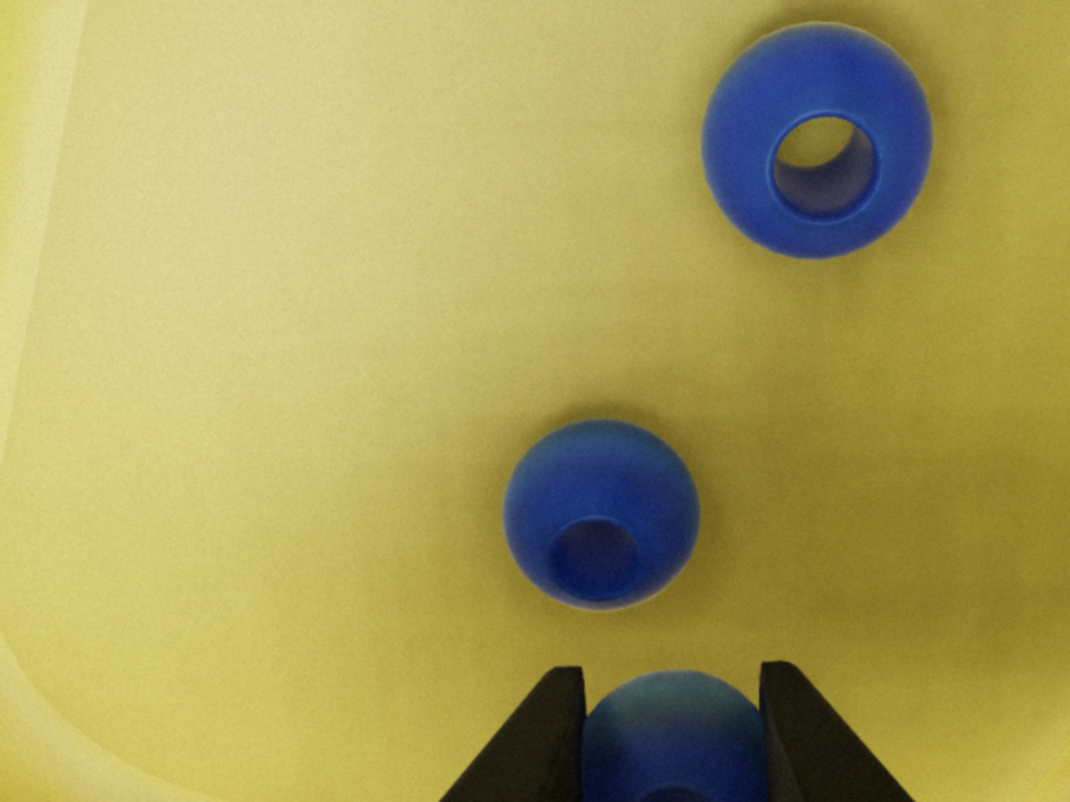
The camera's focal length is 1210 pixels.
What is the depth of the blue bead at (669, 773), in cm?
10.5
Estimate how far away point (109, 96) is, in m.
0.105
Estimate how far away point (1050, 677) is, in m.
0.136
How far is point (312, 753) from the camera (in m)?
0.141
